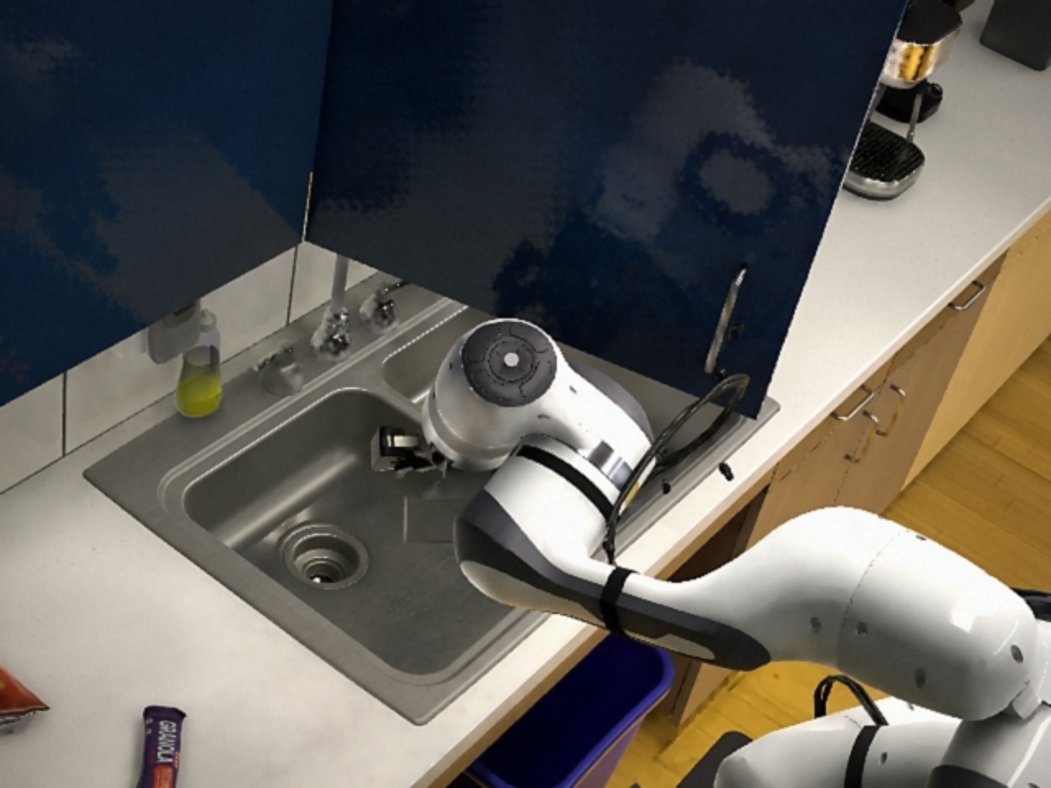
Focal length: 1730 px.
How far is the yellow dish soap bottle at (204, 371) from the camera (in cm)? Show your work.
Physical span ~ 5.2 cm
Opposite edges: (180, 371), (221, 371)
Apparent span = 221 - 180 = 41 px
Distance = focal length * physical span / apparent span = 1730 * 5.2 / 41 = 219.4 cm
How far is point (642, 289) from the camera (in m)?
1.505
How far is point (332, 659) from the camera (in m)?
1.978
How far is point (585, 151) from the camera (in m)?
1.449
